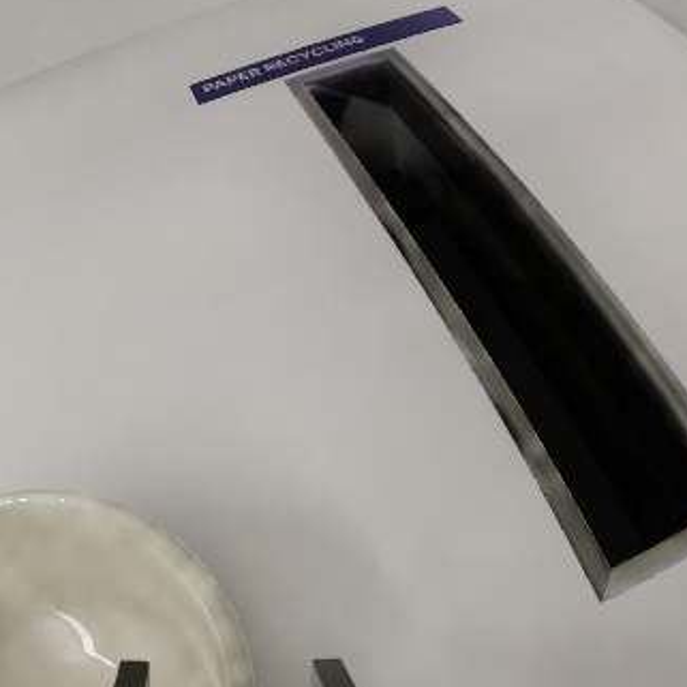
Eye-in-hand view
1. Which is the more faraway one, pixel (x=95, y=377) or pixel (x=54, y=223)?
pixel (x=54, y=223)
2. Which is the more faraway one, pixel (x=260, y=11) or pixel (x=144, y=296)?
pixel (x=260, y=11)
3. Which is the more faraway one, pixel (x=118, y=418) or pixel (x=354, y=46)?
pixel (x=354, y=46)
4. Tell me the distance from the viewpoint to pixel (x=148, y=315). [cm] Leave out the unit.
31.2
